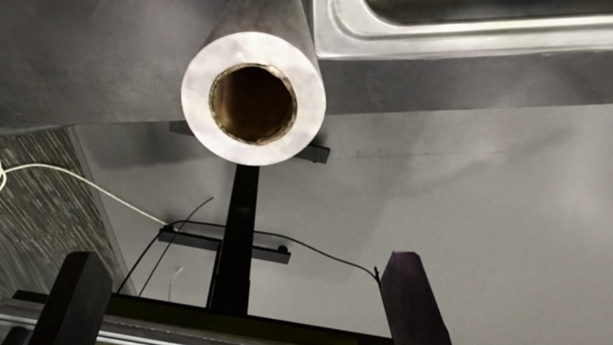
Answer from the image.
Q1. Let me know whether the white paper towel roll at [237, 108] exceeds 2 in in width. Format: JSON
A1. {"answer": true}

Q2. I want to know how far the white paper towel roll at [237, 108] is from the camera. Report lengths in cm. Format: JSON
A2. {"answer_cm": 19.6}

